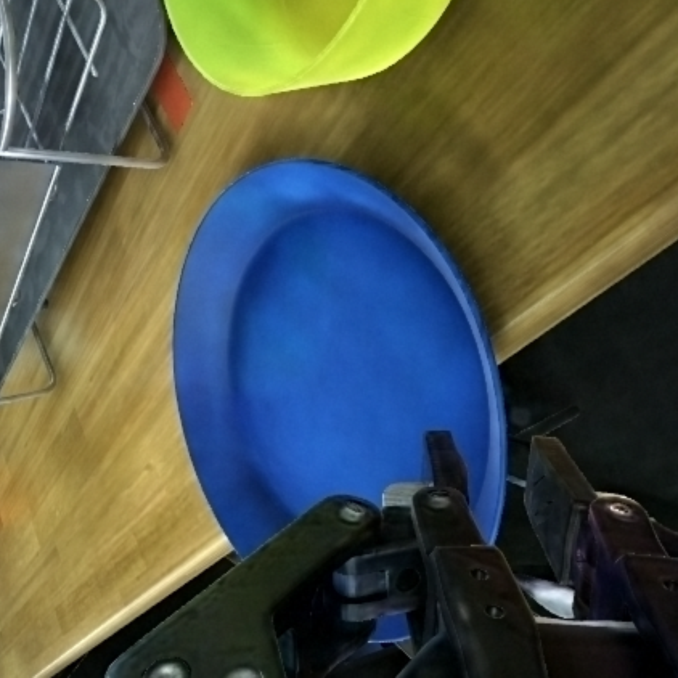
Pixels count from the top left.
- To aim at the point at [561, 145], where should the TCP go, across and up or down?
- 21 mm right, then 89 mm up
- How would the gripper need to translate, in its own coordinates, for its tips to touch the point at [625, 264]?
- 42 mm right, then 55 mm up, then 21 mm forward
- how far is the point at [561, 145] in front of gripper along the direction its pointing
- about 25 mm
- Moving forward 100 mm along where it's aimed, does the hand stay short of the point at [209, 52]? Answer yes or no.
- no
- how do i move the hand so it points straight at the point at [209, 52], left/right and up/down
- 91 mm left, then 122 mm up
